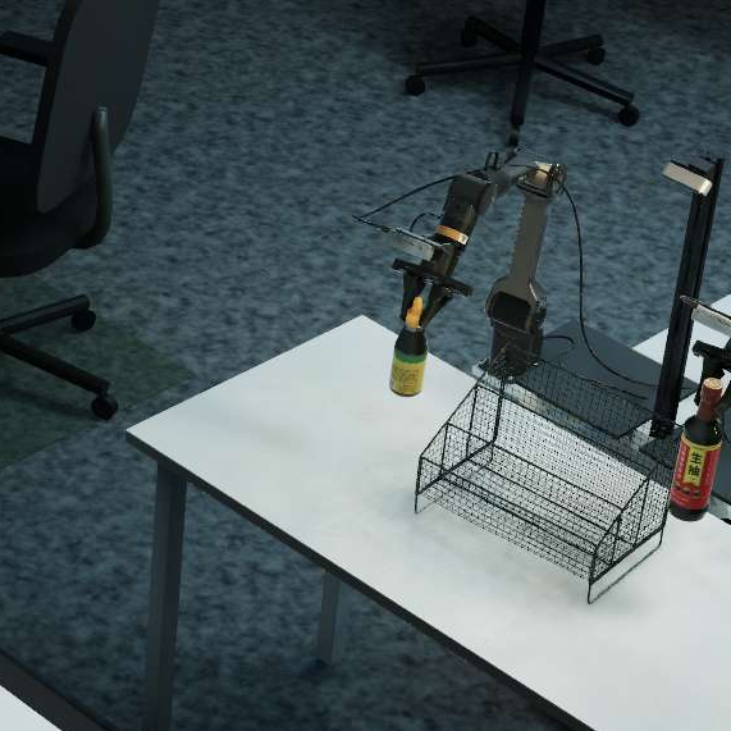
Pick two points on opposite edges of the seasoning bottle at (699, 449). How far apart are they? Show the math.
Physical size ≈ 6.2 cm
Edges: (679, 445), (719, 454)
Apparent size = sqrt((719 - 679)^2 + (454 - 445)^2) = 41 px
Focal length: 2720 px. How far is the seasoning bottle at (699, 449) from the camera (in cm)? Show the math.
Distance = focal length * physical size / apparent size = 2720 * 6.2 / 41 = 411.3 cm
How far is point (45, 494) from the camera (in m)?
5.788
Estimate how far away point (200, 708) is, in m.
5.246
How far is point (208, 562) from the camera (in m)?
5.636
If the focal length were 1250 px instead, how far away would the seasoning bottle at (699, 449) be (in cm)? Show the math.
Distance = focal length * physical size / apparent size = 1250 * 6.2 / 41 = 189.0 cm
